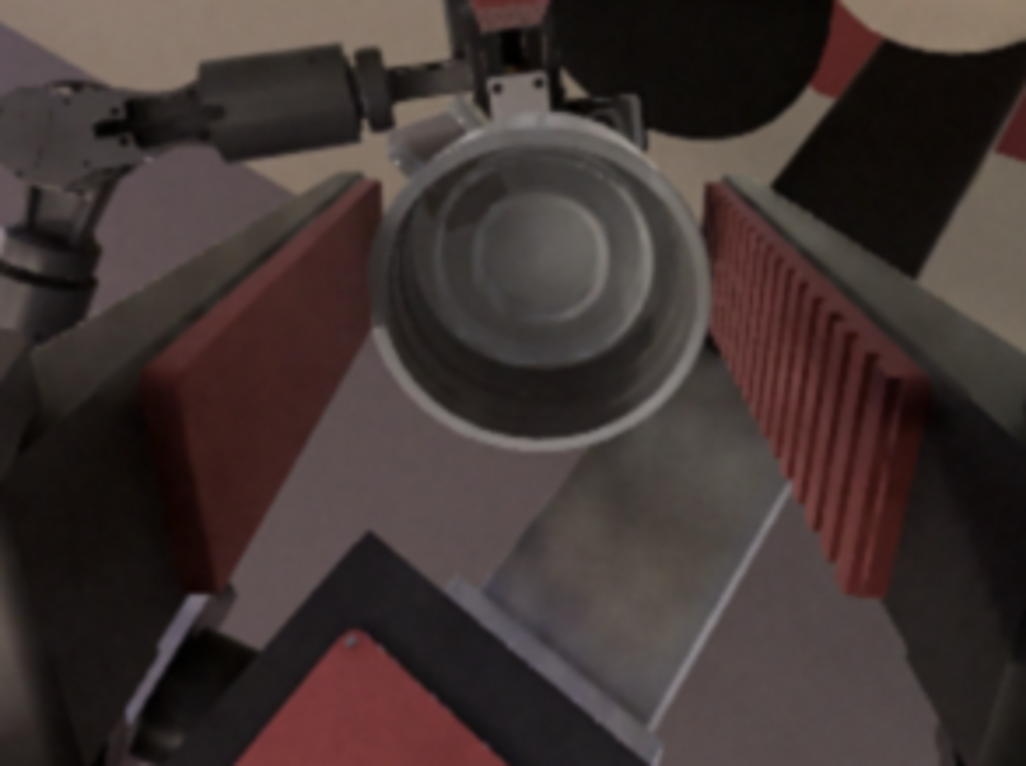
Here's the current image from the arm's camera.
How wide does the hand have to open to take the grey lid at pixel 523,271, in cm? About 5.2 cm across.
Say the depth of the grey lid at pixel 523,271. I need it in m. Somewhere near 0.137 m.
